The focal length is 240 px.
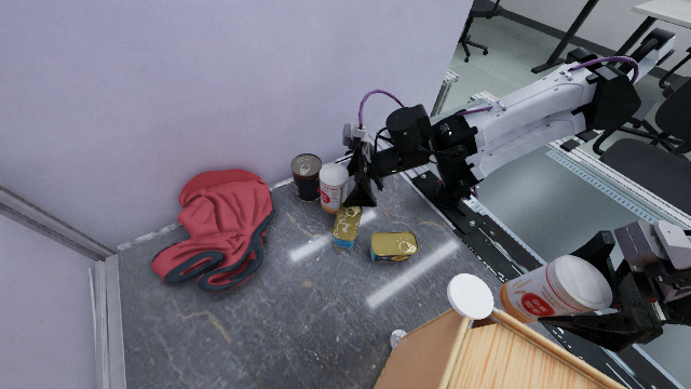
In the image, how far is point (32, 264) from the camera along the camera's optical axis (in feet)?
1.328

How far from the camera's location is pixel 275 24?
43.9 centimetres

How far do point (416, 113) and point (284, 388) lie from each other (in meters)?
0.514

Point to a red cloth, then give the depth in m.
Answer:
[241,219], 0.561 m

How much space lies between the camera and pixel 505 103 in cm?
42.5

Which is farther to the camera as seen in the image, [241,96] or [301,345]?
[241,96]

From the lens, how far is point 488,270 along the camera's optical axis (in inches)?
21.65

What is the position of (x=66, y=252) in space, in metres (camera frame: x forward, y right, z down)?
(0.481, -0.550, 0.114)

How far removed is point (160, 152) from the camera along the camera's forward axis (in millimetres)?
490

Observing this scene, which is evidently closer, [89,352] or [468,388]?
[468,388]

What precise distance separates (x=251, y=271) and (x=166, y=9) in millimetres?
449

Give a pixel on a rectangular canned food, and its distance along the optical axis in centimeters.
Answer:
[350,229], 54.1 centimeters

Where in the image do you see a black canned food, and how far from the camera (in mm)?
(305, 177), 562 mm

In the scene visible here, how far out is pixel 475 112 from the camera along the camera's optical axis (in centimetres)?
44.8

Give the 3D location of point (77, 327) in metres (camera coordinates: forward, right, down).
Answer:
(0.431, -0.473, 0.235)

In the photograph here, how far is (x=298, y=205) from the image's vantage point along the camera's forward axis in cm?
63.0

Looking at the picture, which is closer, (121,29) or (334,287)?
(121,29)

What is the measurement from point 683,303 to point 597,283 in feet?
0.205

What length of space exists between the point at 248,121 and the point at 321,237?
0.309m

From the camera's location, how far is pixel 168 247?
51.3 centimetres
